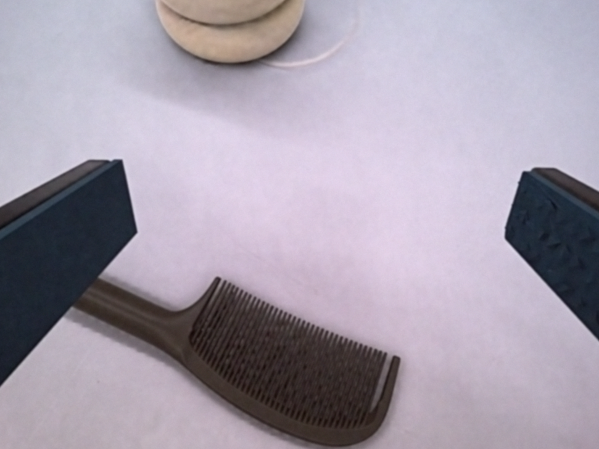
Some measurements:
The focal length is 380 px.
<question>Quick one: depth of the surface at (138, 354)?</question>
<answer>About 19.5 cm.</answer>
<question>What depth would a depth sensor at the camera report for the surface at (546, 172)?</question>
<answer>Around 8.6 cm.</answer>
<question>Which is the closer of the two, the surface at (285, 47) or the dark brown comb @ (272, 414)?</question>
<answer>Looks like the dark brown comb @ (272, 414).</answer>
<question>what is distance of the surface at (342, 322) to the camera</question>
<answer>That's 20.1 cm.</answer>
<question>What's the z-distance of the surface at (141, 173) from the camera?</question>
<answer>Depth: 23.7 cm.</answer>
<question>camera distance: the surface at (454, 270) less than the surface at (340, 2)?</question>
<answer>yes</answer>
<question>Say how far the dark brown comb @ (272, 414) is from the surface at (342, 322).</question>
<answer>It comes to 5.6 cm.</answer>
